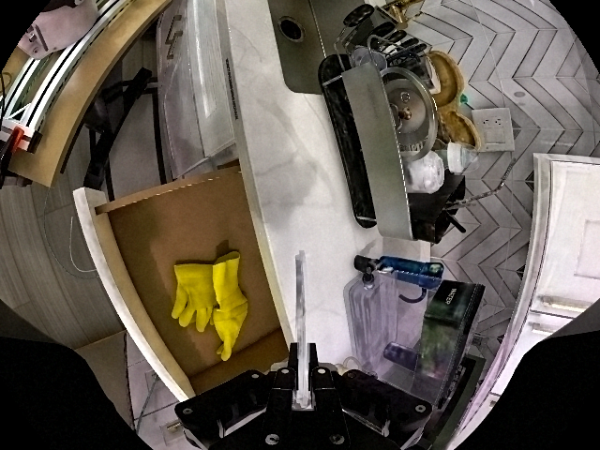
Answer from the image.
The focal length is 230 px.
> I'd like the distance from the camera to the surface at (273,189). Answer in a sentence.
Its depth is about 0.326 meters.
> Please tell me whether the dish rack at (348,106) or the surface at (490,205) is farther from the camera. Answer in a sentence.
The surface at (490,205) lies farther out.
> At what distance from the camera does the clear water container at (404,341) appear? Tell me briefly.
Maybe 0.352 meters.
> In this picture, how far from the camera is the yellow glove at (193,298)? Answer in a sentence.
I'd estimate 0.404 meters.
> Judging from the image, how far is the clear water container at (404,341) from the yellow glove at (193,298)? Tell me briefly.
Roughly 0.406 meters in a straight line.
